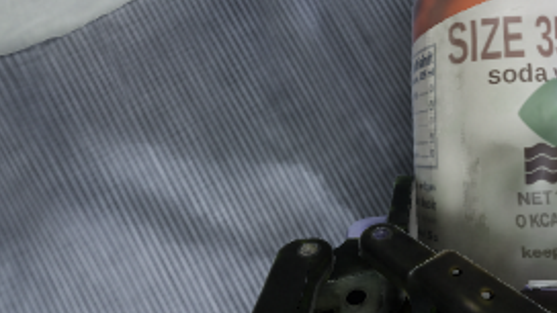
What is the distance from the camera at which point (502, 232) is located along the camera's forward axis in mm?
101

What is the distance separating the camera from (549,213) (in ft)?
0.318

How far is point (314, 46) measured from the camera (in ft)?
0.590

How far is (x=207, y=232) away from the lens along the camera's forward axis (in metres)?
0.200

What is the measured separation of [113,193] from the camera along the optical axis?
21.4cm

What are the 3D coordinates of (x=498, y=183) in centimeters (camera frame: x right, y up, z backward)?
(6.2, -0.8, -10.1)

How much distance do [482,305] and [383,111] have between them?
0.113 metres

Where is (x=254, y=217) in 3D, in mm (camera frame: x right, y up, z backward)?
(-5, -25, -193)

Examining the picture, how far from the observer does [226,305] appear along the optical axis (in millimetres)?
197

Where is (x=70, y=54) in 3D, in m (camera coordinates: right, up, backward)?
(-0.084, 0.049, -0.221)

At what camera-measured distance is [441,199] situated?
11.5 cm

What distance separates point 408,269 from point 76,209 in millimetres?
164

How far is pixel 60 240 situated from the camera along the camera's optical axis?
0.721 feet

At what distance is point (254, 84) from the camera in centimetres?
19.2
